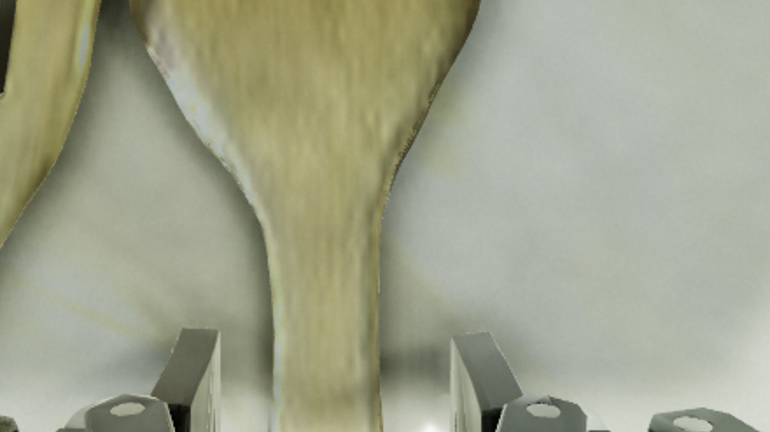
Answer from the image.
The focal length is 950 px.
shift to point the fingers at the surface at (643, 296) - right 6.0 centimetres, up 1.3 centimetres
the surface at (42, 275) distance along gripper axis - 0.6 centimetres
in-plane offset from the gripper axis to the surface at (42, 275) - left 5.7 centimetres, up 1.8 centimetres
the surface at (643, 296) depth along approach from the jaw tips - 0.7 centimetres
